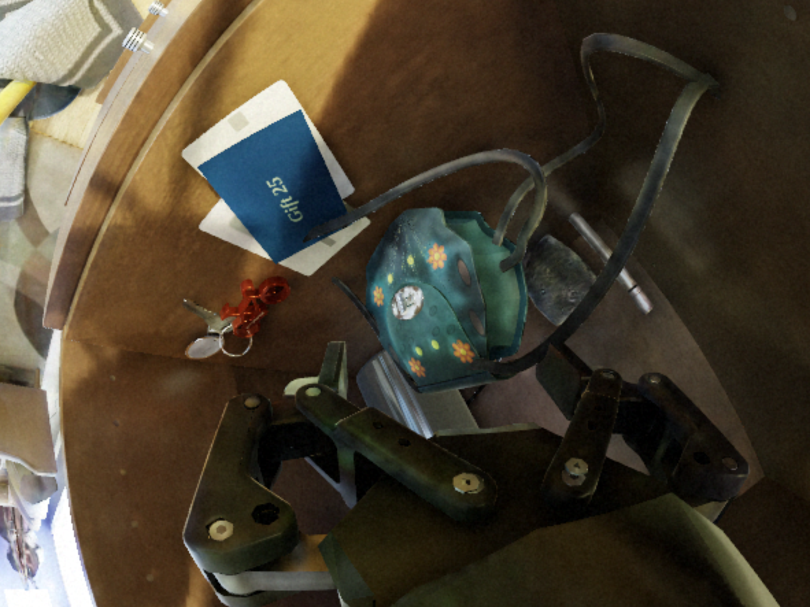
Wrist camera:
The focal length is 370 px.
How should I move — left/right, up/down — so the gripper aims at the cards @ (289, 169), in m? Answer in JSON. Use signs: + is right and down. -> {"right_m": -0.070, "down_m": -0.082}
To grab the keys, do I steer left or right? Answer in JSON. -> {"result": "left"}
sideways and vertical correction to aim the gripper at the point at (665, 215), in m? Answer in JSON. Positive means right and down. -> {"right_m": 0.175, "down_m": -0.069}
